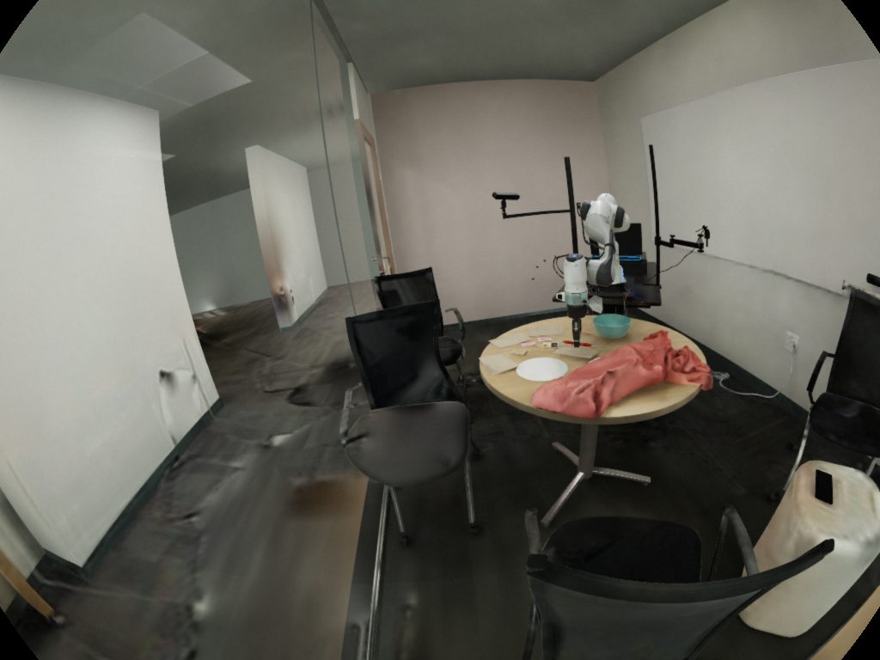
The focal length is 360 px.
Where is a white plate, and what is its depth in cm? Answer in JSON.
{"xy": [536, 366], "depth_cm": 126.4}
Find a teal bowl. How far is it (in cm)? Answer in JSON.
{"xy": [601, 321], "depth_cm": 151.0}
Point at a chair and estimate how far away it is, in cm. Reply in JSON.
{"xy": [643, 563], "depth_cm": 67.9}
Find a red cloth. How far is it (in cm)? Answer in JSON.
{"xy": [603, 377], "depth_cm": 98.1}
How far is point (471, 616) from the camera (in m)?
1.004
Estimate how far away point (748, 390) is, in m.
1.872
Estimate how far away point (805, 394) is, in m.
1.361
